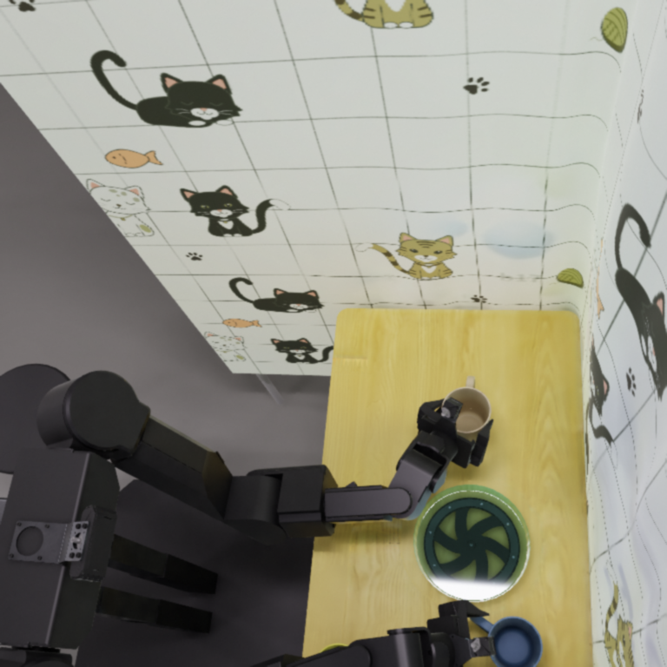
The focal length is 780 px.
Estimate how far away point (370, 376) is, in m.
1.612
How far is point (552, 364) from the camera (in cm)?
155.5
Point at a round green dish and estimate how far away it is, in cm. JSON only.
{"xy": [490, 546], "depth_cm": 142.2}
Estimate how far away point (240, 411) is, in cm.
244.8
